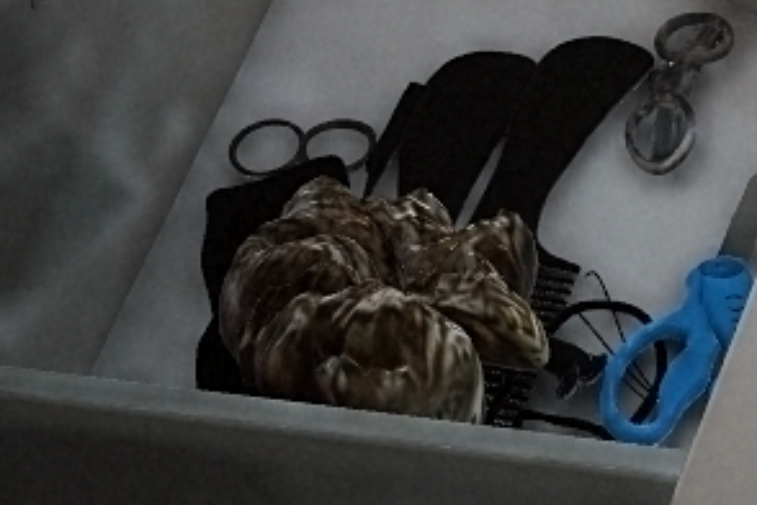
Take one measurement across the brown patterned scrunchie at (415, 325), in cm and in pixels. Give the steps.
Real size: about 9.9 cm
Opposite edges: (224, 278), (538, 317)
Size in the image = sqrt((538 - 224)^2 + (317 - 278)^2) = 316 px
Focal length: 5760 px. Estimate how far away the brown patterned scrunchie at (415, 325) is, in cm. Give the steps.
Distance = focal length * real size / size in the image = 5760 * 9.9 / 316 = 180.5 cm
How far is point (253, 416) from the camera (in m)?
1.73
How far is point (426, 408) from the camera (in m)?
1.77
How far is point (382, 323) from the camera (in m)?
1.77
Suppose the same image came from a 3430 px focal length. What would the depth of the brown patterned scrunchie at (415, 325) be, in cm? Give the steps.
Distance = focal length * real size / size in the image = 3430 * 9.9 / 316 = 107.5 cm
